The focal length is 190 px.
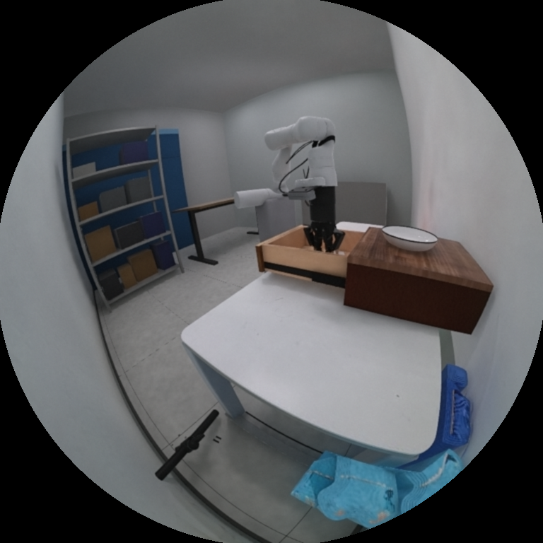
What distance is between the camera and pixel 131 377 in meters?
0.787

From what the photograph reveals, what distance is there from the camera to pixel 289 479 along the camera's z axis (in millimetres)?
372

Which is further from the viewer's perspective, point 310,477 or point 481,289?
point 481,289

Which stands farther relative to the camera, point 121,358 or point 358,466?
point 121,358

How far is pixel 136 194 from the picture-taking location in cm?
152.2

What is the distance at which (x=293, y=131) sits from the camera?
45.5cm

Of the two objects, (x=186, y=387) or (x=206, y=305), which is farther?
(x=206, y=305)

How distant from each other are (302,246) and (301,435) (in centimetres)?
79.6

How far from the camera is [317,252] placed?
0.499m

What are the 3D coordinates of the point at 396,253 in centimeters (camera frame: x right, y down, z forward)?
(30.9, -4.5, 40.0)

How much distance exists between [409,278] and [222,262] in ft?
7.070

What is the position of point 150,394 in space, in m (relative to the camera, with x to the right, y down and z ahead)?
(-0.637, 0.648, 0.706)

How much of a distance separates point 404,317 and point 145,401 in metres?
1.162

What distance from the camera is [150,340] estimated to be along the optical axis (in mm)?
1096

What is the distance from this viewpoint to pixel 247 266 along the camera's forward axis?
2.102 m

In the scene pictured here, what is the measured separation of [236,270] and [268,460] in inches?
69.60

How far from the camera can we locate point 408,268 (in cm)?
33.4
